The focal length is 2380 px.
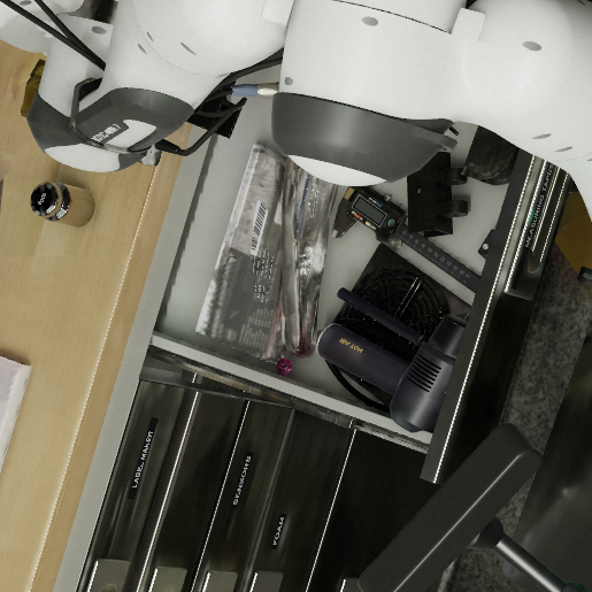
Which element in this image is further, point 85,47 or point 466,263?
point 466,263

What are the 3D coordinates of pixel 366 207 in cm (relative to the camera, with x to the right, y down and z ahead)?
(6.8, -8.6, 232.2)

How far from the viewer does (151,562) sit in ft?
8.008

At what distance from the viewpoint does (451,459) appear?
7.142ft

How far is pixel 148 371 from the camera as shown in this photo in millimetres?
2409

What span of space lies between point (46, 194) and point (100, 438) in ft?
0.812

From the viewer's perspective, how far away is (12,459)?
7.705ft

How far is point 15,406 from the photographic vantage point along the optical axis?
2346mm

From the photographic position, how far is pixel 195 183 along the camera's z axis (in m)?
2.356

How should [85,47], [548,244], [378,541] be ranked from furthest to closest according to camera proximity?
[378,541] → [548,244] → [85,47]

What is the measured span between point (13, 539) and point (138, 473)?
150 millimetres

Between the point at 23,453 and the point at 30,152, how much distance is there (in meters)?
0.303

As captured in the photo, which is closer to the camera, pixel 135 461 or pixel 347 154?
pixel 347 154

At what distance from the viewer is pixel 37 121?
1.878 meters

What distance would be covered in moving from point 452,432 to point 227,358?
304 millimetres

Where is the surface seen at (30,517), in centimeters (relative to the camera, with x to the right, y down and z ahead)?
(-25.9, 21.7, 232.6)

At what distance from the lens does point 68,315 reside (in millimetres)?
2334
